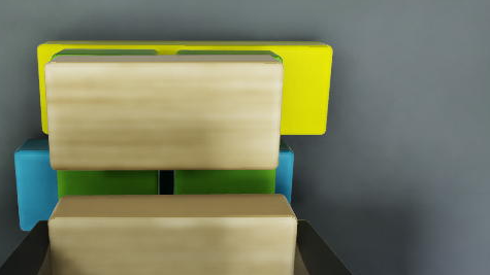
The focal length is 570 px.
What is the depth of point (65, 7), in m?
0.17
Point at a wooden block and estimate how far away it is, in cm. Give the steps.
Location: (224, 271)
Edges: (51, 257), (294, 256)
Size in pixels = √((294 - 51)² + (257 - 256)²) = 243 px
Actual size ≈ 5.5 cm
Depth = focal length · actual size / size in pixels = 570 · 5.5 / 243 = 12.9 cm
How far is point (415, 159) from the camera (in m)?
0.19
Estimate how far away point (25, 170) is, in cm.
17.0
